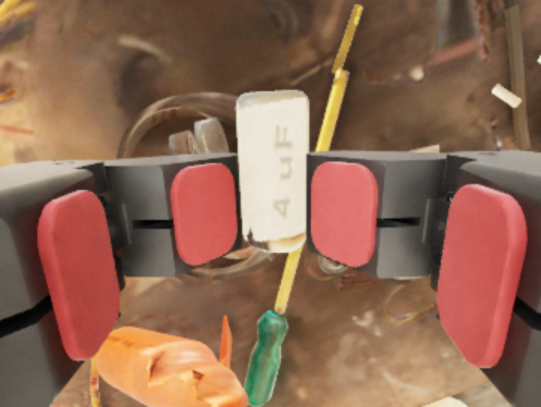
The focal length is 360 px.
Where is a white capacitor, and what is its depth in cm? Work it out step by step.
Location: (280, 178)
Edge pixels: (272, 91), (272, 252)
Apparent size = 252 - 91 = 161 px
True size ≈ 6.0 cm
Depth = focal length × true size / apparent size = 360 × 6.0 / 161 = 13.4 cm
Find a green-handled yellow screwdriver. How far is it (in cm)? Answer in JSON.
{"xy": [274, 326], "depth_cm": 26.6}
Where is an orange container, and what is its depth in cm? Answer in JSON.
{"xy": [175, 364], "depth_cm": 21.0}
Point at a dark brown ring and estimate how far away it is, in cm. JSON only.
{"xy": [211, 101], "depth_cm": 20.8}
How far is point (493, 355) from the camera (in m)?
0.07
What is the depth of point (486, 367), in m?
0.07
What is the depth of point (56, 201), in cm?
6.8
